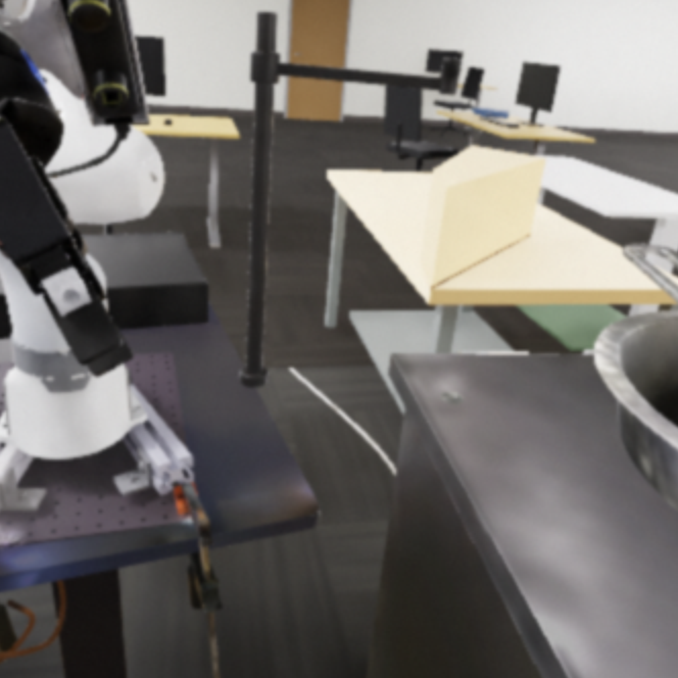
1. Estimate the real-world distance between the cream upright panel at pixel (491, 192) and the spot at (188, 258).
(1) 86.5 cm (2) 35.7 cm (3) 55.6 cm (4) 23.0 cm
1
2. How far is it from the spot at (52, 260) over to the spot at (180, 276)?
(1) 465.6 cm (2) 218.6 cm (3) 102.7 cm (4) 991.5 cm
3
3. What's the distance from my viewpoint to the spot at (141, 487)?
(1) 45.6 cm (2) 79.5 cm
2
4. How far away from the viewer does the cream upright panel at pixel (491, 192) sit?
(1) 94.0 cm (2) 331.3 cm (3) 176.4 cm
3
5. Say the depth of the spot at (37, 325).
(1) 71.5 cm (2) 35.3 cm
1
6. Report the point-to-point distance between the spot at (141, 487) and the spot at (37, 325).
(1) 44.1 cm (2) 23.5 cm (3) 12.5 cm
2
